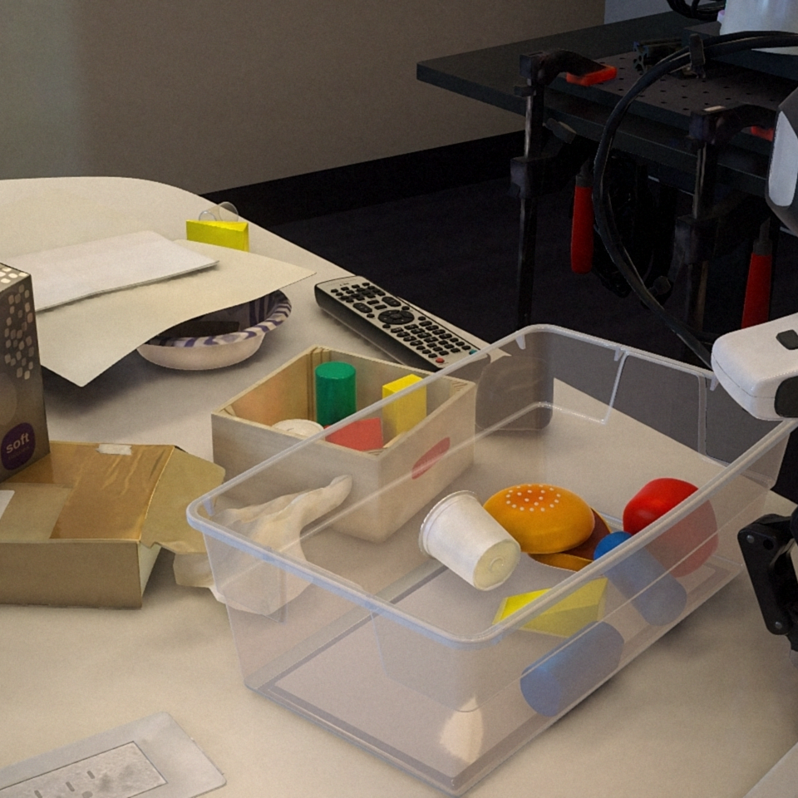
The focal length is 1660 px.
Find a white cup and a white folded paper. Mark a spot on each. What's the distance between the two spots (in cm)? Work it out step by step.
White cup: at (467, 521), depth ≈ 99.6 cm
White folded paper: at (115, 259), depth ≈ 139.6 cm
Gap across the image ≈ 32.2 cm
Depth gap = 139.6 − 99.6 = 40.0 cm
Straight-line distance = √(gap across the image² + depth gap²) = √(32.2² + 40.0²) = 51.4 cm
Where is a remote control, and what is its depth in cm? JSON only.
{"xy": [445, 349], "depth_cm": 128.3}
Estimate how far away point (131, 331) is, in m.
1.243
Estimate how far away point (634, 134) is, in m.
1.358
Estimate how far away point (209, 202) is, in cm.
167.7
